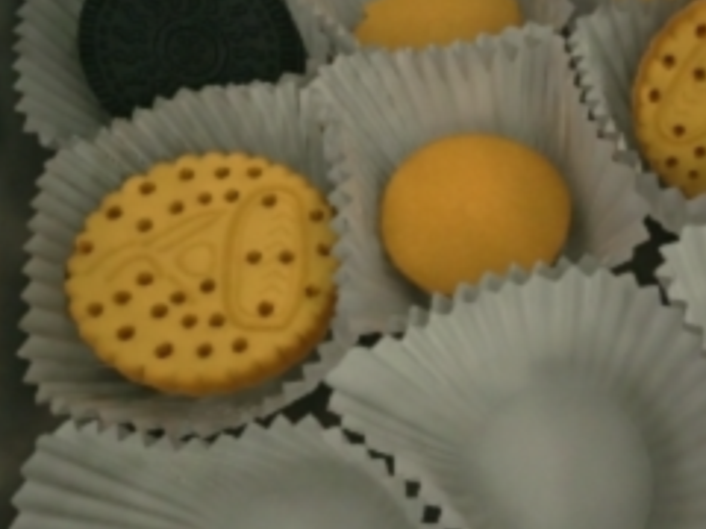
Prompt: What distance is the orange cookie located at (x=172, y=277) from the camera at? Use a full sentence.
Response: The orange cookie located at (x=172, y=277) is at a depth of 0.137 meters.

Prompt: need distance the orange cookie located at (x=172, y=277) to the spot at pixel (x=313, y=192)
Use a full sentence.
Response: The vector from the orange cookie located at (x=172, y=277) to the spot at pixel (x=313, y=192) has a length of 0.029 meters.

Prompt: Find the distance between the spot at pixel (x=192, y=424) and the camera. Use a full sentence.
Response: The spot at pixel (x=192, y=424) appears at a camera distance of 0.120 meters.

